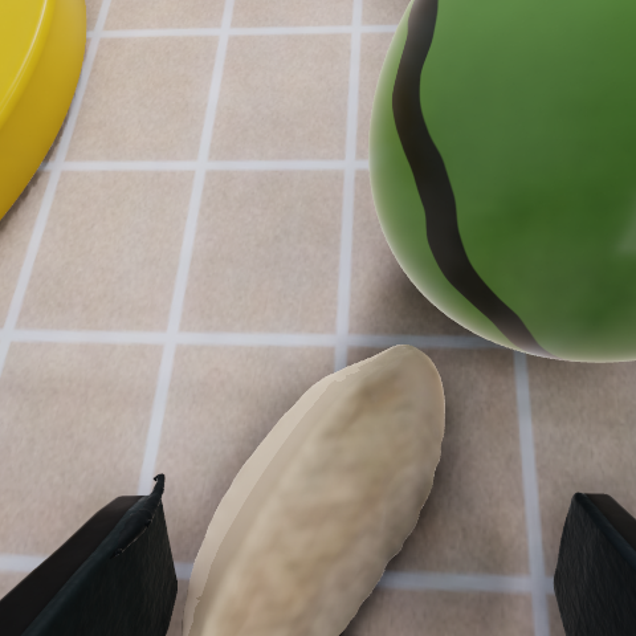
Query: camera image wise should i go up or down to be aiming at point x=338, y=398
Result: up
